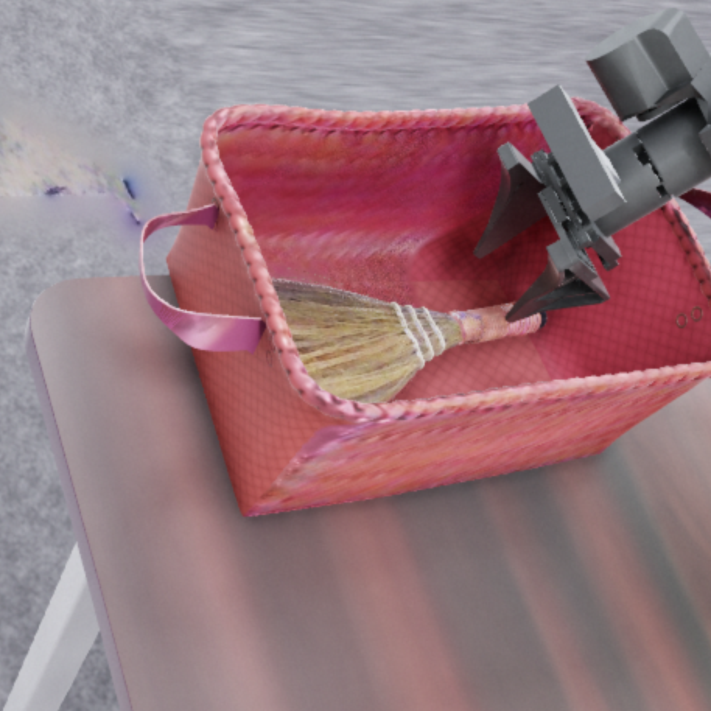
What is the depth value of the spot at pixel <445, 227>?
Approx. 117.4 cm
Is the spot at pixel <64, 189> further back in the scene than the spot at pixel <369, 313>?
Yep
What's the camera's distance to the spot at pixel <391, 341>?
Approx. 110.2 cm
